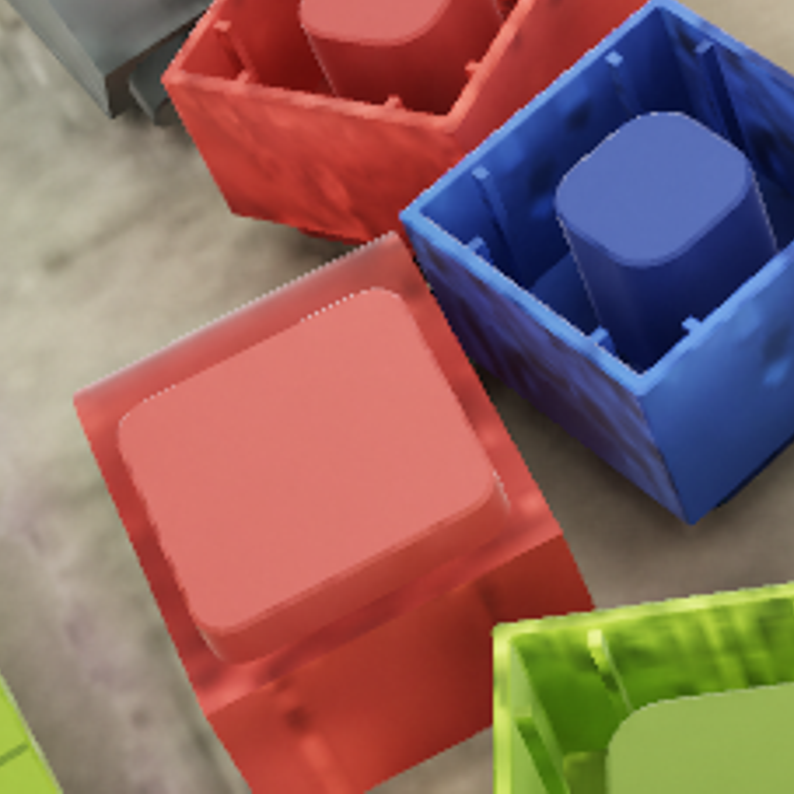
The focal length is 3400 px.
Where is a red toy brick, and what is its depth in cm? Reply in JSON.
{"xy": [320, 596], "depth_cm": 26.8}
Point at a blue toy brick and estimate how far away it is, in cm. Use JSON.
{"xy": [690, 218], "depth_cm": 28.3}
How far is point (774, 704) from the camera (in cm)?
25.0
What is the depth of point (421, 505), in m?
0.270
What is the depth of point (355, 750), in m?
0.279
